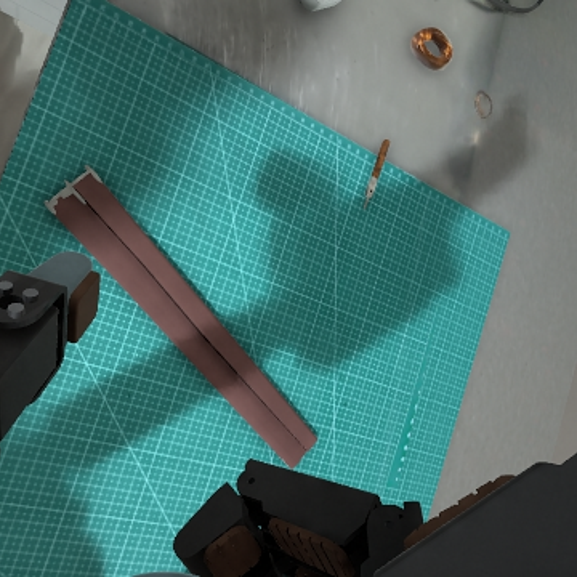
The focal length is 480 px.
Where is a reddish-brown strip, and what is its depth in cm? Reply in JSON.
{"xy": [201, 337], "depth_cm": 35.8}
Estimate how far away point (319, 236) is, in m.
0.40
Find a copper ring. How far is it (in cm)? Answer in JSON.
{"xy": [422, 37], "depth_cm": 42.2}
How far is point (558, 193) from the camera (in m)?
0.53
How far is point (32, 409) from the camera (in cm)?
31.8
